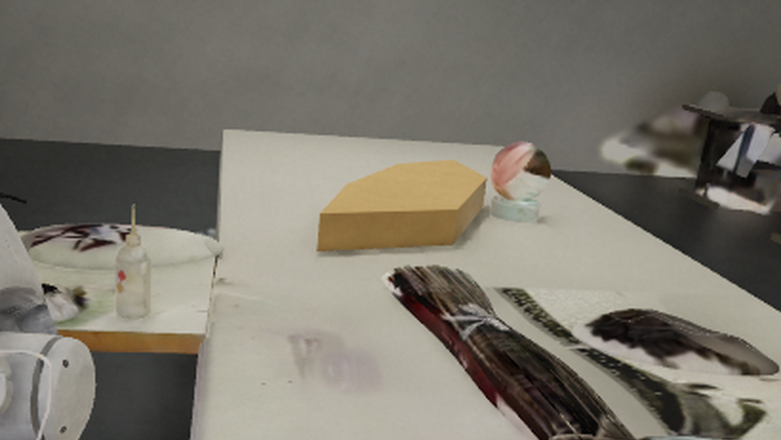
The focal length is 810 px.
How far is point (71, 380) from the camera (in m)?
0.532
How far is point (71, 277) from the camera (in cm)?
157.6
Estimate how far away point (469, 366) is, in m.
1.330
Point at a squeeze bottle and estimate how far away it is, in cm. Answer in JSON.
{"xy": [134, 271], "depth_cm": 138.0}
